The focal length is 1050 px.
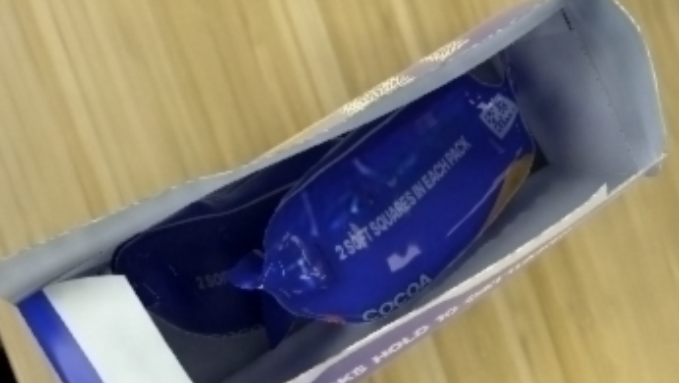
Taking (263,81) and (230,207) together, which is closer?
(230,207)

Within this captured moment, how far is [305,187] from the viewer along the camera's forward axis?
34.6 cm

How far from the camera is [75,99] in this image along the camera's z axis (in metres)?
0.43

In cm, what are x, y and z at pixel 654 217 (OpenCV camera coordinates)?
(13.4, 1.1, 43.6)

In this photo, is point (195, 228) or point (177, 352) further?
point (177, 352)

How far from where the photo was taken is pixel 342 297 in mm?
342

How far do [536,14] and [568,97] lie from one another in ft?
0.24

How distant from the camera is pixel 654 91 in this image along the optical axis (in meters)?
0.27

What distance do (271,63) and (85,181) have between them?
3.49 inches

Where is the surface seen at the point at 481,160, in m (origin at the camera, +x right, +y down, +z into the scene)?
(0.049, -0.011, 0.357)

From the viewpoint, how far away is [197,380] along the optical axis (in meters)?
0.43

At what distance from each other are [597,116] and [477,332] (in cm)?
14.6

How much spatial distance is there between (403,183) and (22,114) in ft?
0.56

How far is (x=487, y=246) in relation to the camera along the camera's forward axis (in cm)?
36.0

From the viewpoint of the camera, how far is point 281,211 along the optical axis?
0.34m

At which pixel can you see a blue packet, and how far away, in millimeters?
[391, 246], 344 millimeters

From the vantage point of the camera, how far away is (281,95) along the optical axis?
431mm
